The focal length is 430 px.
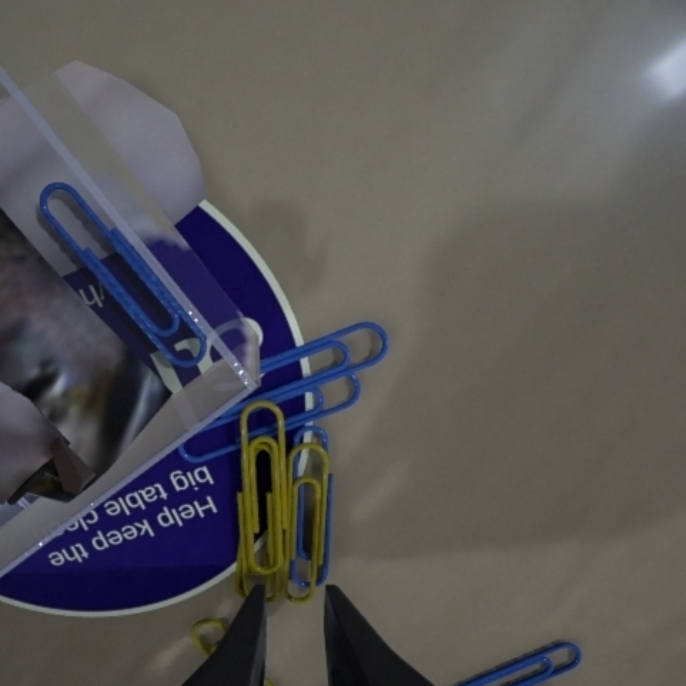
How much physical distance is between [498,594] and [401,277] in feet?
0.32

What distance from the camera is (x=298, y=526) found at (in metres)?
0.11

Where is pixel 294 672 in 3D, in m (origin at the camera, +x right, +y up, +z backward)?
(-0.016, -0.104, -0.125)

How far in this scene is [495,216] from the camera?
0.11 m

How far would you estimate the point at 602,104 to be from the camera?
0.11 meters

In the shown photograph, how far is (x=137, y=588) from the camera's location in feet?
0.36

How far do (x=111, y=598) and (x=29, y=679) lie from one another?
0.04 m

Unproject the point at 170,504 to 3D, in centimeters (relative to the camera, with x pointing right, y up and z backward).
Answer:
(-4.8, -4.5, -10.9)

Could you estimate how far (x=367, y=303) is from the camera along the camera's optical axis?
108 millimetres

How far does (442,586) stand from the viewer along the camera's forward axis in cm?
12.6

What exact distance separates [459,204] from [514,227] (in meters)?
0.01

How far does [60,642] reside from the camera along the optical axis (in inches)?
4.36

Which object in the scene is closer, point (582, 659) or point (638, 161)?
point (638, 161)

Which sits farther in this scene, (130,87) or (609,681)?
(609,681)

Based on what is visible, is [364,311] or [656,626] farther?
[656,626]

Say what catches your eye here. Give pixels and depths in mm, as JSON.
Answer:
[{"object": "yellow paper clip", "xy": [315, 556], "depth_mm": 114}]

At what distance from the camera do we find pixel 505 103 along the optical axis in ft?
0.34

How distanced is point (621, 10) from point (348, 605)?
137 mm
